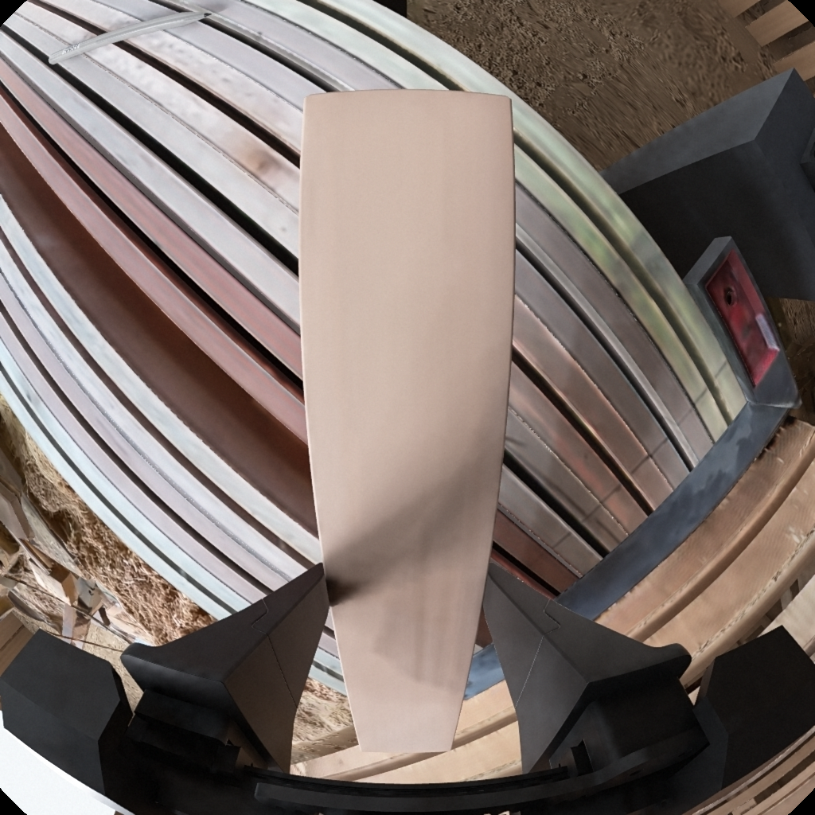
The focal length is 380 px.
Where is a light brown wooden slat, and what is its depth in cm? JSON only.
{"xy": [434, 411], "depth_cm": 9.9}
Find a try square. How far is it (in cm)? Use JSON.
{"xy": [720, 273], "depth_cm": 14.4}
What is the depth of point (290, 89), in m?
0.127
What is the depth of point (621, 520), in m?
0.184
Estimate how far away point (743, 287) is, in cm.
14.5
